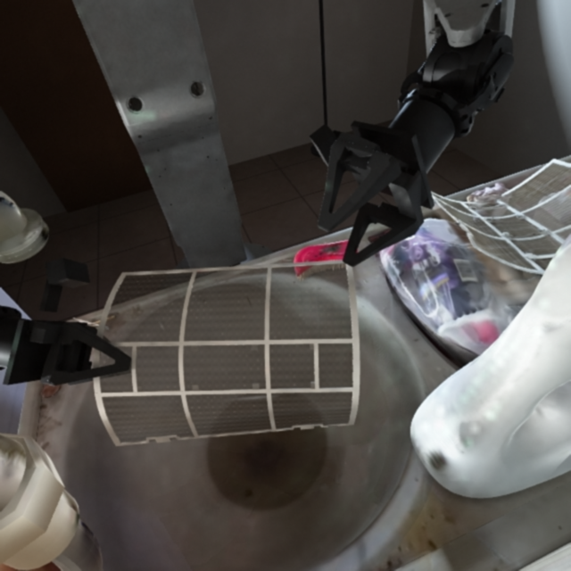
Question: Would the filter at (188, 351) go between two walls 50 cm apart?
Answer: Yes.

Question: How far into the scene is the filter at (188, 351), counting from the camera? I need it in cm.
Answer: 40.9 cm.

